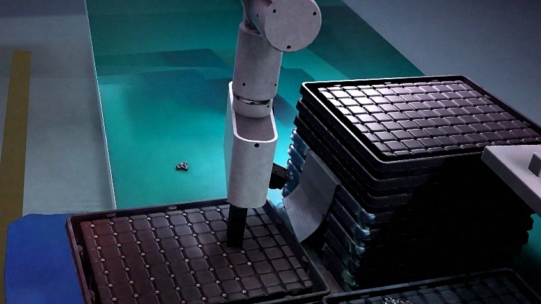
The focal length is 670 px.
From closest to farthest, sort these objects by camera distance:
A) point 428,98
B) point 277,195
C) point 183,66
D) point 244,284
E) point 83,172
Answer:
point 244,284 < point 428,98 < point 277,195 < point 183,66 < point 83,172

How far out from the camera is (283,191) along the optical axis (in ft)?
3.29

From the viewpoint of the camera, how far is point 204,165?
1099 millimetres

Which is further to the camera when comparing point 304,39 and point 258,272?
point 258,272

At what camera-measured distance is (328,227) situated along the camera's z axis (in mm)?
885

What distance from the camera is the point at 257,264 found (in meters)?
0.84

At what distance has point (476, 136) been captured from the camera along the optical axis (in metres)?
0.85

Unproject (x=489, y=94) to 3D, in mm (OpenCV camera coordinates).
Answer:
(321, -84, 986)

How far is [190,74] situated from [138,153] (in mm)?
350

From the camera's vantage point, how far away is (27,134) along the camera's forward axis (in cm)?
247.0

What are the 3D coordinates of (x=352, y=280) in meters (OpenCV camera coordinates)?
(0.103, 0.161, 0.842)

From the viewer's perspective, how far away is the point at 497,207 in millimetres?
886

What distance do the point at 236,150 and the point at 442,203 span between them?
282 millimetres

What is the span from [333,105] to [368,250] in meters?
0.20

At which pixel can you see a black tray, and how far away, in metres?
(268, 241), 0.885 metres

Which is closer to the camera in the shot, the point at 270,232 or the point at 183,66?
the point at 270,232

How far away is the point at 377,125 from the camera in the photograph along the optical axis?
0.84 meters

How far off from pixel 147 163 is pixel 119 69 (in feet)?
1.23
